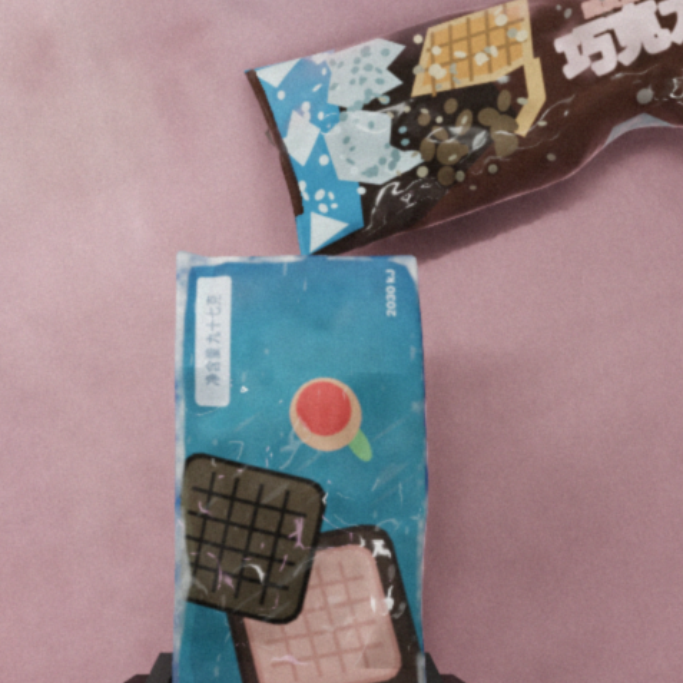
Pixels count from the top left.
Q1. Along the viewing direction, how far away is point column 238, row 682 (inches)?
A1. 6.4 in

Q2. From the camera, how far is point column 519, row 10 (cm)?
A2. 28.0 cm

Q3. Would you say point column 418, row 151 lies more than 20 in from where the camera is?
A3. no

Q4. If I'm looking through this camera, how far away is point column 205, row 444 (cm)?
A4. 16.2 cm

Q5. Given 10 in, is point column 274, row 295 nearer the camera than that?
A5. yes

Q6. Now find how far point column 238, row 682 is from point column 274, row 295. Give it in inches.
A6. 3.3 in

